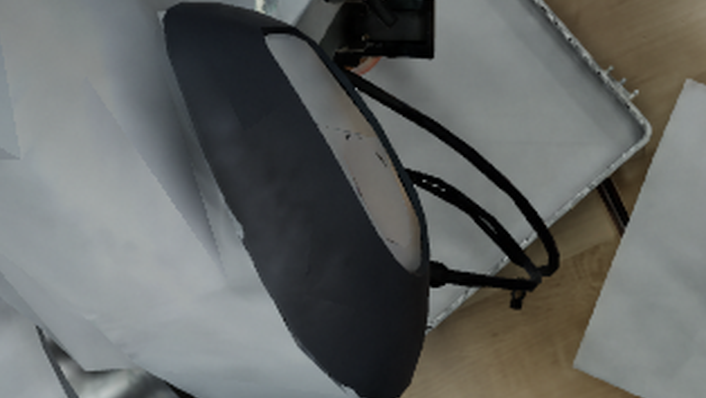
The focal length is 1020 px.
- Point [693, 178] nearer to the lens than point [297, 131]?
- no
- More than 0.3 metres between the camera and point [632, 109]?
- yes
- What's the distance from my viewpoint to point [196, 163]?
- 0.223 metres
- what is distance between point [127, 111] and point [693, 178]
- 0.385 metres
